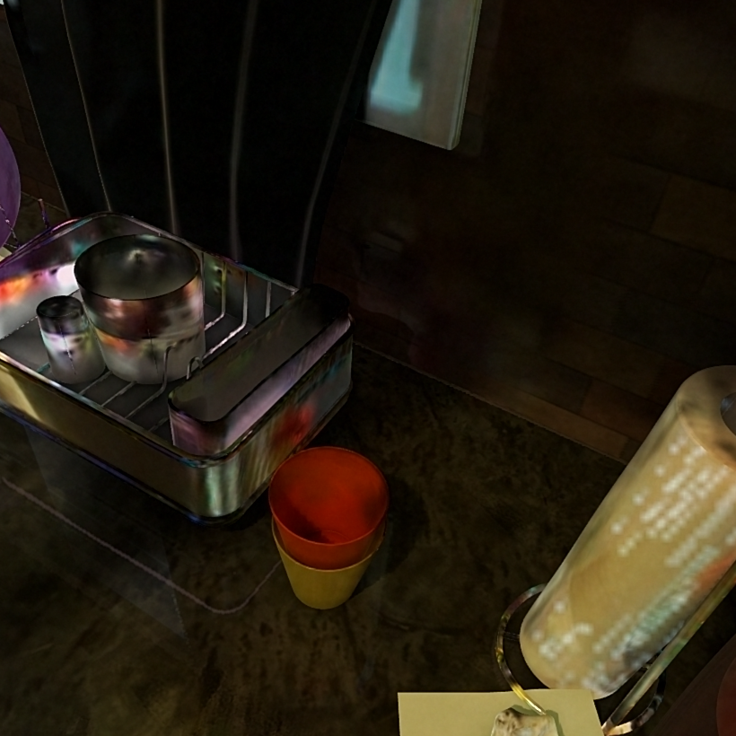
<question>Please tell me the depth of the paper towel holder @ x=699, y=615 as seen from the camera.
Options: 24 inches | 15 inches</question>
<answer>15 inches</answer>
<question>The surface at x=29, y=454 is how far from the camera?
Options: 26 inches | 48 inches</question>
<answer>26 inches</answer>
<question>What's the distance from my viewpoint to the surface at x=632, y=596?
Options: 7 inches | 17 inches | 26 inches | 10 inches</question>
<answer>17 inches</answer>
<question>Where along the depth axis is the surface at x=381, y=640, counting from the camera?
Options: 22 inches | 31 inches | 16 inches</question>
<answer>22 inches</answer>
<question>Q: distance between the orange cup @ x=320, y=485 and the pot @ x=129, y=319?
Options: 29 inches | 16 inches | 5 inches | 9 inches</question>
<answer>9 inches</answer>
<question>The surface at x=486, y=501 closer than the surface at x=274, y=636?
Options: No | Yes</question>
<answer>No</answer>
